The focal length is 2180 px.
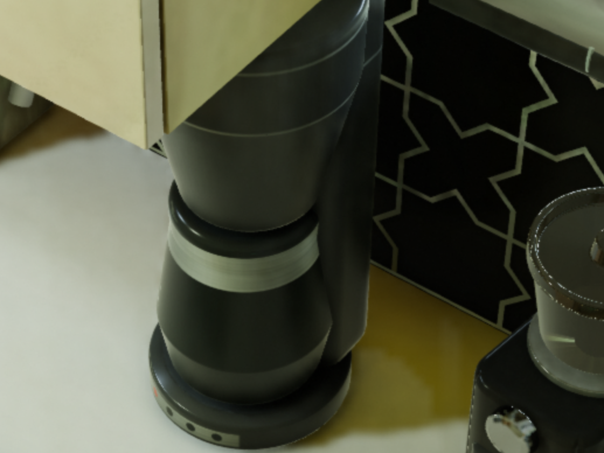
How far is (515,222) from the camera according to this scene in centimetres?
175.4

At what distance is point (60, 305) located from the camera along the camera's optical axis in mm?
1861

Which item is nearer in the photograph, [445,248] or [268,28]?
[268,28]

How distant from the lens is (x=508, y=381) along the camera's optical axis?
1.585m

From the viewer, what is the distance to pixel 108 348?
1827 mm

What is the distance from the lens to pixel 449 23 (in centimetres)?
166.7

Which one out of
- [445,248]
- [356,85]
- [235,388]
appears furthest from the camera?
[445,248]

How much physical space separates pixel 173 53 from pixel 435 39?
0.400 metres

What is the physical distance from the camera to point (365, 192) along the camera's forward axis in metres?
1.665

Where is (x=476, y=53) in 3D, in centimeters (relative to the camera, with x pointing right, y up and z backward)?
(13.3, 13.2, -166.8)

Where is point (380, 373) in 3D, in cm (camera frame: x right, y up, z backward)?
(6.5, -12.2, -181.2)

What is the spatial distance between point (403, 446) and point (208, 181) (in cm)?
31.9

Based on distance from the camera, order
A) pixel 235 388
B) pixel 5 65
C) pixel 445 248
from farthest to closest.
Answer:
pixel 445 248, pixel 235 388, pixel 5 65

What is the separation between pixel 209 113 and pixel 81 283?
420mm

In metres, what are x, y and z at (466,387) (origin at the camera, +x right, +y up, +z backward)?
(0.136, -0.133, -1.803)

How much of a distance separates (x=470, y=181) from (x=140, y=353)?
31.2 cm

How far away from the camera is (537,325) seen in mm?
1618

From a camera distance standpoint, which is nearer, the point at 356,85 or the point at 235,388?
the point at 356,85

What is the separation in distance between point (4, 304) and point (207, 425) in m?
0.236

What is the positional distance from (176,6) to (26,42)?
0.374ft

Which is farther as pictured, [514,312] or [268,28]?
[514,312]

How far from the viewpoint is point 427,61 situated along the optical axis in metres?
1.706

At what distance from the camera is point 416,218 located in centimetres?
182.7
